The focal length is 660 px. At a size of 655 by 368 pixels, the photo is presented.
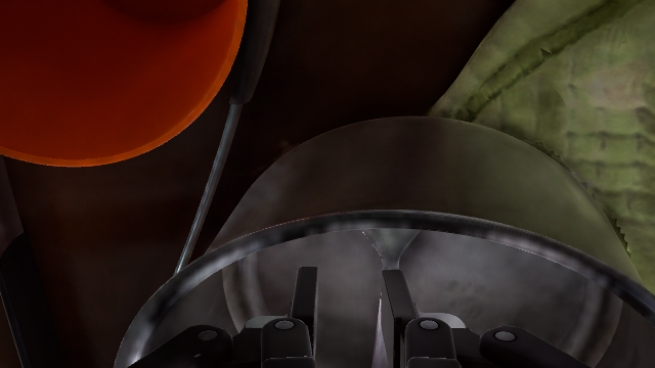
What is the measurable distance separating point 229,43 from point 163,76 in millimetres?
32

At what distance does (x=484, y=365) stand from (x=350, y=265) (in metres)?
0.079

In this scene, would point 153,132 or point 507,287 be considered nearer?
point 153,132

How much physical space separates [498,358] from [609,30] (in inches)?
3.67

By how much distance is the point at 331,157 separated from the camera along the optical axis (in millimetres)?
176

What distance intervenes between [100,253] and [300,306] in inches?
4.00

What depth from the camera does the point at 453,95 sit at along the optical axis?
0.200 meters

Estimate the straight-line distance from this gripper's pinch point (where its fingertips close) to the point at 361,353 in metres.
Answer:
0.047

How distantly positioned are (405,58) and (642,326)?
107mm

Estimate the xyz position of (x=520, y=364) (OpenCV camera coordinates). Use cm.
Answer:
(4.5, 4.2, 15.3)

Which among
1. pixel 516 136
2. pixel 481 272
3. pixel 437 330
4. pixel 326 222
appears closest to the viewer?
pixel 326 222

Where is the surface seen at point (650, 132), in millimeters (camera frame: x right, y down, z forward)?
(87, -14, 178)

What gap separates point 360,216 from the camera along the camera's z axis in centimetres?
13.1

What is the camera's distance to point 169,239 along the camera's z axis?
24.4 cm

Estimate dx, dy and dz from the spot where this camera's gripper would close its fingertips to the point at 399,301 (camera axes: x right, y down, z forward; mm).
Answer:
(13, -4, -27)

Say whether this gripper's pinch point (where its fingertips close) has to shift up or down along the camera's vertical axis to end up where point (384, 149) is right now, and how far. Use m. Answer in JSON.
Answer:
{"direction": "up", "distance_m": 0.046}

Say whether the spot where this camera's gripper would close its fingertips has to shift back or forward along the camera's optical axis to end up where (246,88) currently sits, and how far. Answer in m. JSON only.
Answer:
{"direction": "back", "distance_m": 0.020}

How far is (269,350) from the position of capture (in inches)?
6.12

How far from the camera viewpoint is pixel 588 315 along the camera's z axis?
0.742 ft

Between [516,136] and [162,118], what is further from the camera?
[516,136]

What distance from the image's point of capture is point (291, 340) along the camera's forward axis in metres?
0.160

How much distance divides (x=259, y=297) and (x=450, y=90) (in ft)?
0.343

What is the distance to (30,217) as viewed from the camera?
242 mm

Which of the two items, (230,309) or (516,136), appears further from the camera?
(230,309)

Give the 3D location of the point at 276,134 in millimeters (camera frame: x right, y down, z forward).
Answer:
(-17, -17, 223)

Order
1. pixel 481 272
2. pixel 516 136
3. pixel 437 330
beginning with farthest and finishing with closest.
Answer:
pixel 481 272 → pixel 516 136 → pixel 437 330

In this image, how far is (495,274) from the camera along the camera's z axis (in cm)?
22.4
